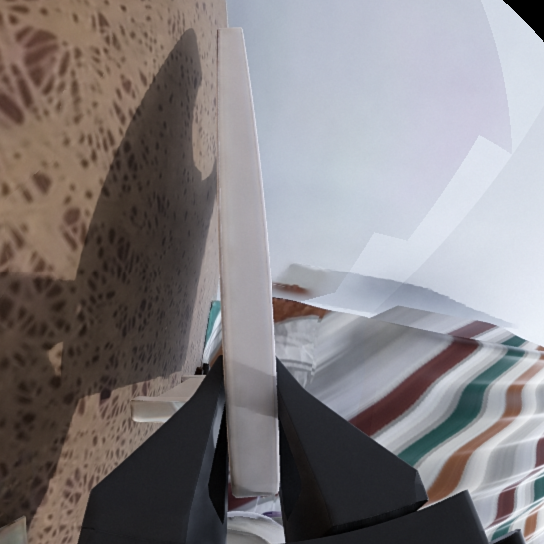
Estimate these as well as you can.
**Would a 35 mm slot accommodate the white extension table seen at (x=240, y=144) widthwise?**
Yes.

